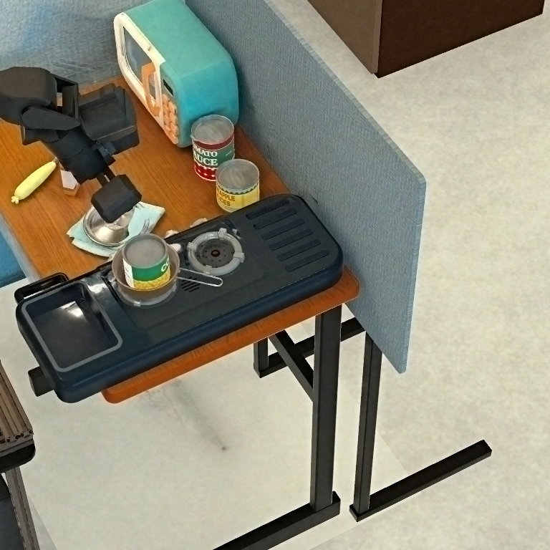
Estimate the real-world distance between the black toy stove @ (102, 349) and the yellow-green handled scoop @ (43, 173).
Roughly 0.35 m.
Give the depth of the black toy stove @ (102, 349) relative to the camera.
It's 2.15 m away.
Tell me the distance from the viewpoint to the folded light blue cloth @ (153, 212).
The folded light blue cloth @ (153, 212) sits about 2.30 m away.
Would you say point (387, 13) is behind the yellow-green handled scoop @ (43, 173), depth-wise, from the camera's view? Return a boolean.
true
